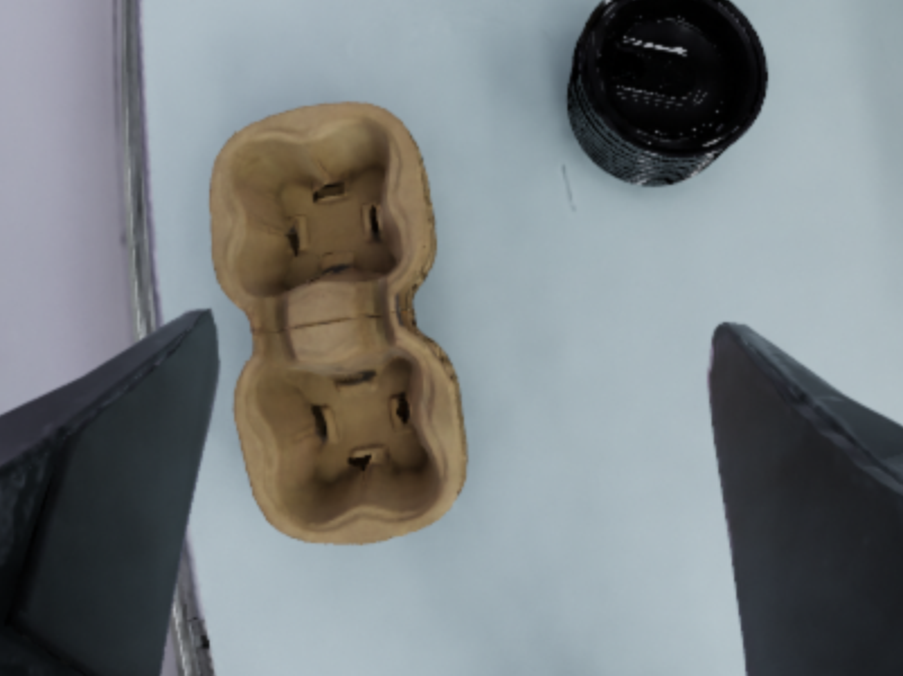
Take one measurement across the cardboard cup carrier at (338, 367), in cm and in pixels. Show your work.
Real span ≈ 21.5 cm
Edge pixels: (299, 108), (365, 545)
Apparent span = √((365 − 299)² + (545 − 108)²) = 442 px
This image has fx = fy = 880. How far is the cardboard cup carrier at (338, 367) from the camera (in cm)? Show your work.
Depth = focal length × real span / apparent span = 880 × 21.5 / 442 = 42.8 cm
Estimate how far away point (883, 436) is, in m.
0.096
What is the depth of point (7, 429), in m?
0.093
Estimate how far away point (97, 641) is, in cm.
10.3
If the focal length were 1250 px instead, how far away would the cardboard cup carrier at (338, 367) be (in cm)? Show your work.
Depth = focal length × real span / apparent span = 1250 × 21.5 / 442 = 60.8 cm
